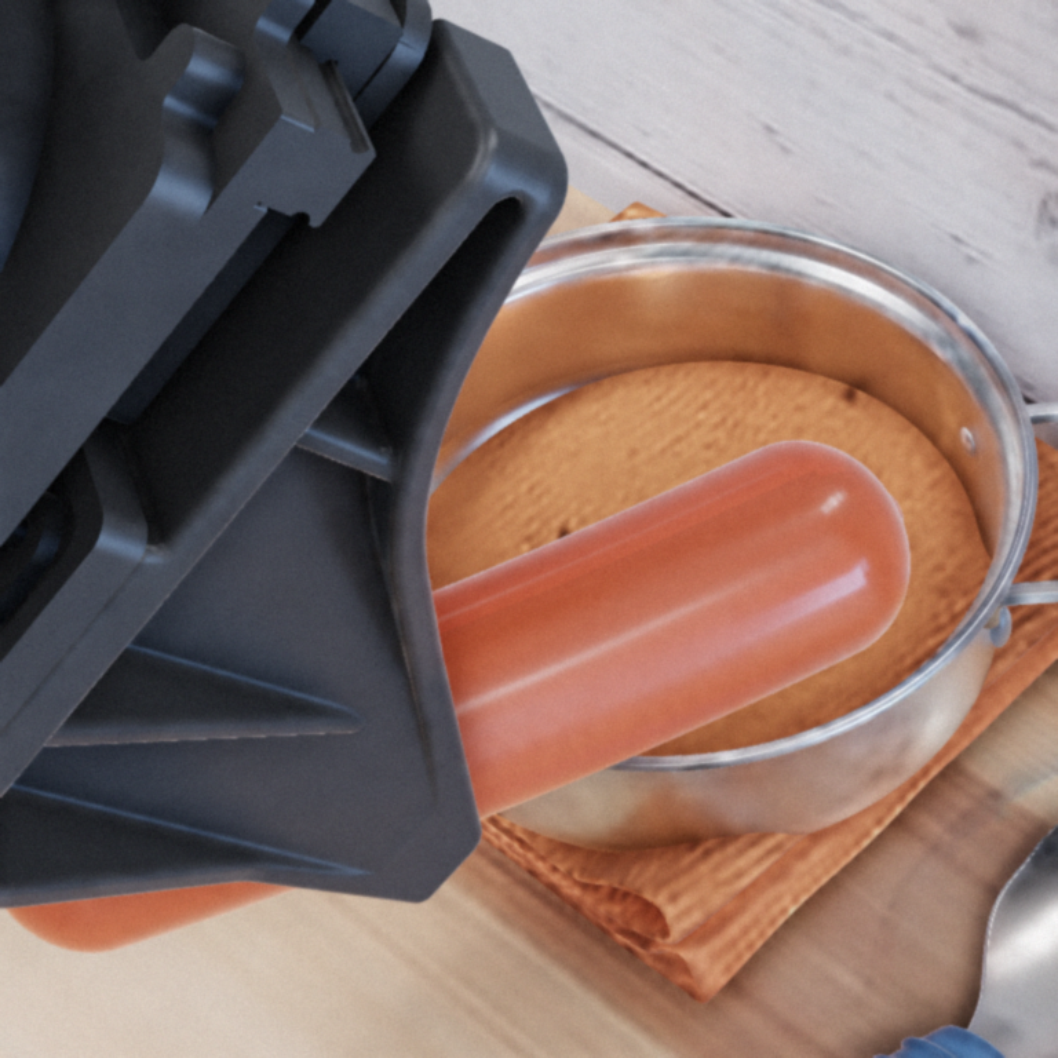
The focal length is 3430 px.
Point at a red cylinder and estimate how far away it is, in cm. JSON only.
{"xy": [794, 584], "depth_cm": 38.9}
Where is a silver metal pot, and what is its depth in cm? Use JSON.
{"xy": [721, 274], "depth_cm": 48.9}
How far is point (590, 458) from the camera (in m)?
0.495
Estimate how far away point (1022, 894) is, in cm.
44.4
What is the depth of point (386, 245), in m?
0.300
